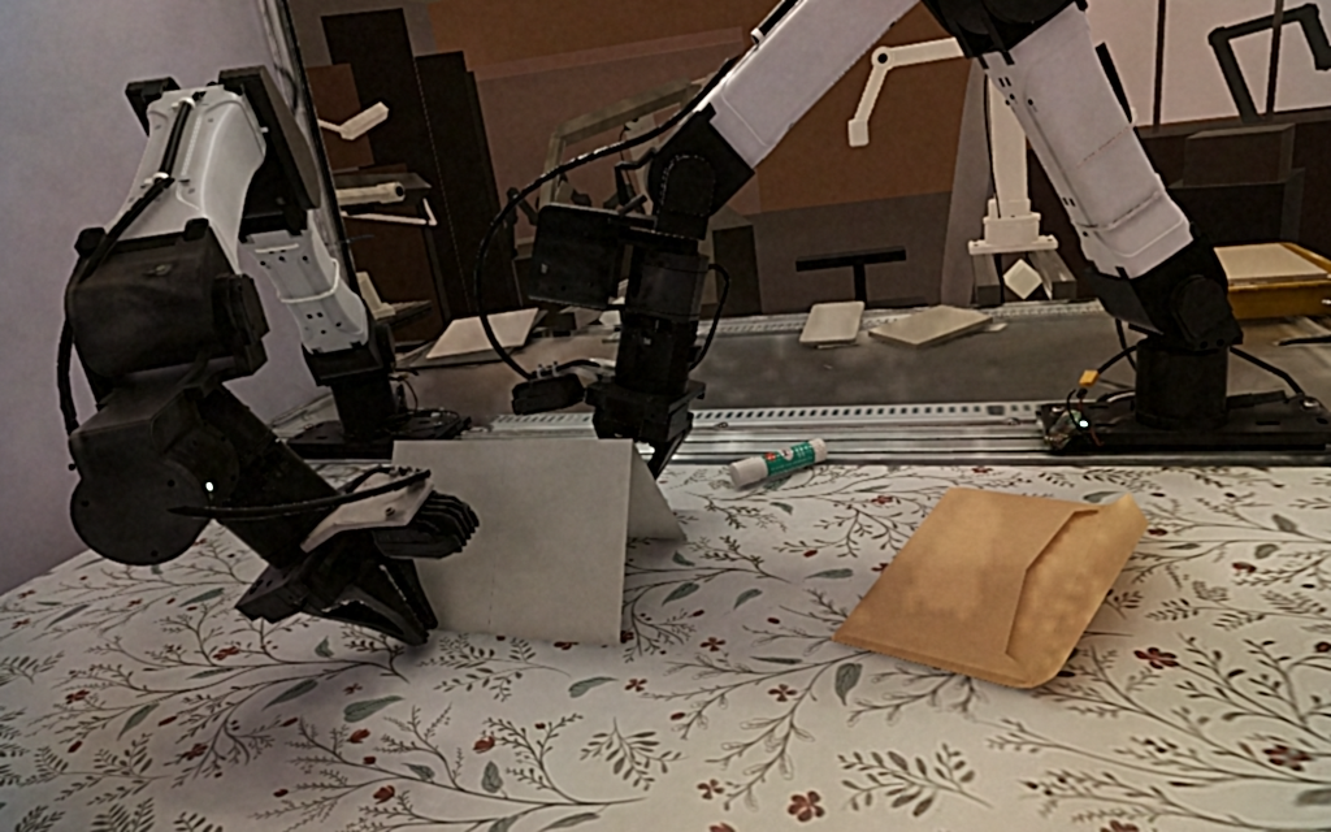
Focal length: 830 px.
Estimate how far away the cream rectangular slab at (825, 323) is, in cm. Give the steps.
True size ≈ 7.3 cm
Edges: (805, 325), (860, 322)
Size in the image = √((860 − 805)² + (325 − 322)²) = 55 px
Distance = focal length × true size / size in the image = 830 × 7.3 / 55 = 110.2 cm
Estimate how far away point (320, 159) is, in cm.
113.9
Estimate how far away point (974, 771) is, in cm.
37.9
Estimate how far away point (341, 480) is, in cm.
86.3
